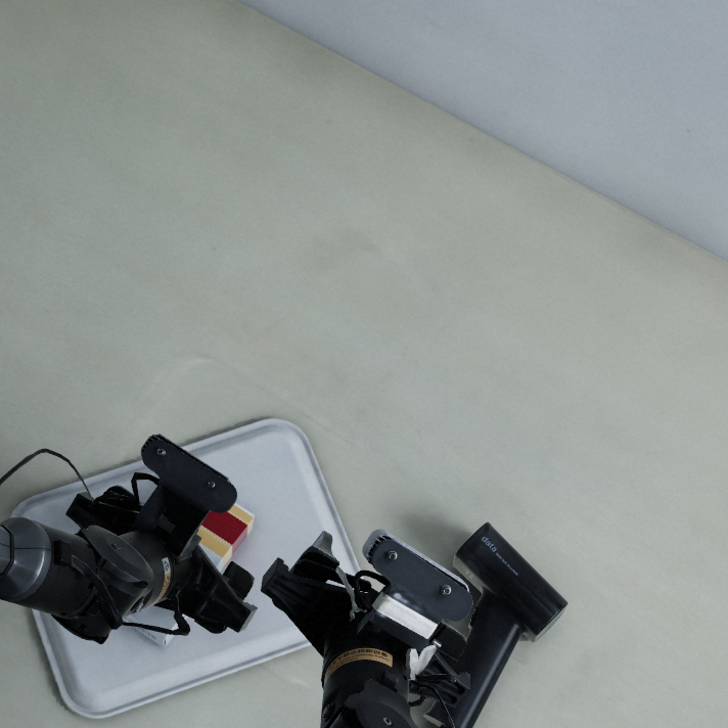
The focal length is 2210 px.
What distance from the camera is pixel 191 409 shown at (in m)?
1.866

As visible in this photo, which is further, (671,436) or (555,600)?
(671,436)

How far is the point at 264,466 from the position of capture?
183.4 centimetres

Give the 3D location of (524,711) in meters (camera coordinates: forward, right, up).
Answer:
(1.781, 0.129, -0.280)

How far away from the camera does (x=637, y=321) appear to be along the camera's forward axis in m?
1.924

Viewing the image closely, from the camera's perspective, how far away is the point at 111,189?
194.2 cm

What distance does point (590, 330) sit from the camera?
75.51 inches

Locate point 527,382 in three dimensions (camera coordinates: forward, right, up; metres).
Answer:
(1.895, 0.140, -0.016)

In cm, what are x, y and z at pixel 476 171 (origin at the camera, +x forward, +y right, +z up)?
(197.3, 10.1, 17.2)

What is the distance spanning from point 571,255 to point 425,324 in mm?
147

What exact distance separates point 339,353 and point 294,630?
25.3 cm

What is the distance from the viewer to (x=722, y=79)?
172.8 centimetres

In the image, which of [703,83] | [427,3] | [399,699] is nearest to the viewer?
[399,699]

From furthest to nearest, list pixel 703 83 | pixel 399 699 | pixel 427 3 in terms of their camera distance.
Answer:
pixel 427 3, pixel 703 83, pixel 399 699

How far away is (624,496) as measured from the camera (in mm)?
1859

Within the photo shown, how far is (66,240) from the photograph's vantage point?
1.920 meters

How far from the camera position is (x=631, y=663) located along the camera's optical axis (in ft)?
5.914

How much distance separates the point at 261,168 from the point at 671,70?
1.304ft

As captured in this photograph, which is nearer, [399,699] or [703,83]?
[399,699]

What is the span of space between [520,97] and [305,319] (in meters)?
0.267

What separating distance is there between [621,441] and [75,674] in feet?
1.639

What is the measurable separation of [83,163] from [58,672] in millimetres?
464

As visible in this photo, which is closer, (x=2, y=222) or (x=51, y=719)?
(x=51, y=719)
